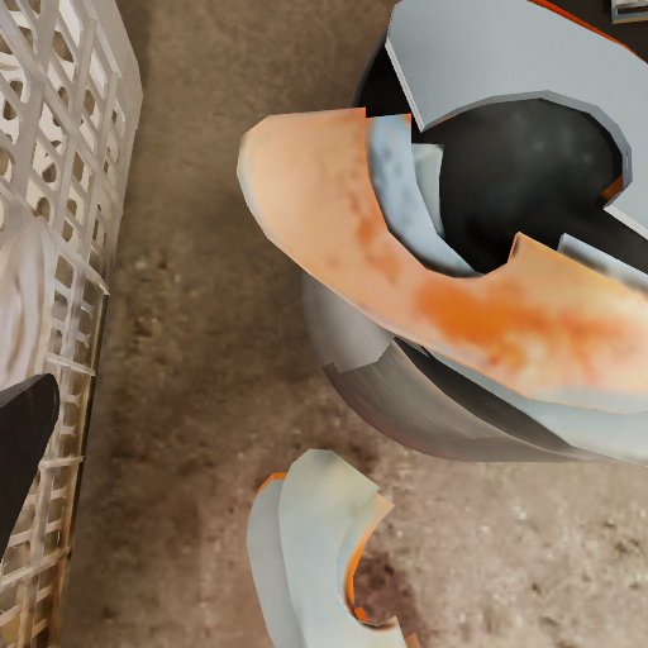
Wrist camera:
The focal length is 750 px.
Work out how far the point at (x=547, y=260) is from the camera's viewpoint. Close to 0.239 metres.
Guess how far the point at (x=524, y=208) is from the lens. Looks like 0.251 metres.
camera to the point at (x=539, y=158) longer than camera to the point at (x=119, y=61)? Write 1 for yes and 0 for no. 0
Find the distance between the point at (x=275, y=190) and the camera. It's 0.237 metres away.
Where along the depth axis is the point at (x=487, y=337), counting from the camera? Looks like 0.234 metres.
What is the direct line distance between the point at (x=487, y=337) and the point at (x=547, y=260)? I get 0.032 metres.
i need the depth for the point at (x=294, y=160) I'd say 0.239 metres.
